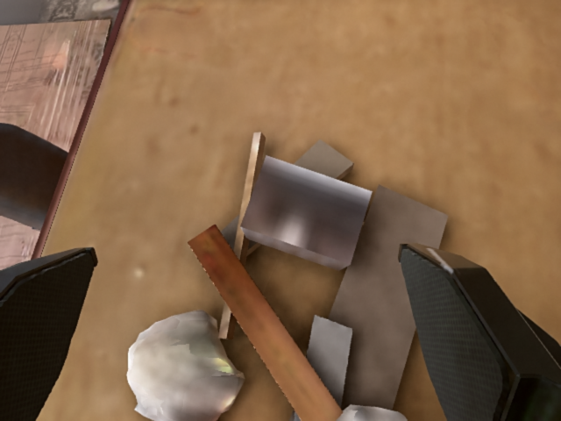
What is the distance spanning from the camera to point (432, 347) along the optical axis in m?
0.09

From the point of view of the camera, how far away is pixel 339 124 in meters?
0.24

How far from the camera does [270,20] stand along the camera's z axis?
0.901ft

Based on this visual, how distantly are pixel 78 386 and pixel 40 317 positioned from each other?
140mm

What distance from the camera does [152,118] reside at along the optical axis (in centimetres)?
25.3

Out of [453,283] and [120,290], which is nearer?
[453,283]

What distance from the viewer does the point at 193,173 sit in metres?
0.24

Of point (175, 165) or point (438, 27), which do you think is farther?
point (438, 27)

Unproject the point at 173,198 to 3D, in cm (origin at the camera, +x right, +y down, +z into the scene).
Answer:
(-6.2, -0.7, 23.2)

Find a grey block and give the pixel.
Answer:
[287, 206]

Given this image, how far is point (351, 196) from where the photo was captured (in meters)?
0.18

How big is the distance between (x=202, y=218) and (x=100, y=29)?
1419 mm

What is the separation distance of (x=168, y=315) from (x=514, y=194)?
19.6 cm

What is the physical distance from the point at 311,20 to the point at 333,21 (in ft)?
0.05

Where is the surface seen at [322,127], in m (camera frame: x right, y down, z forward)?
(0.025, -0.050, 0.242)

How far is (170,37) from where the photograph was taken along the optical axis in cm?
27.6

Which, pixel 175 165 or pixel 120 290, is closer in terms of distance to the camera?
pixel 120 290

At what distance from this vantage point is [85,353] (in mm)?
204
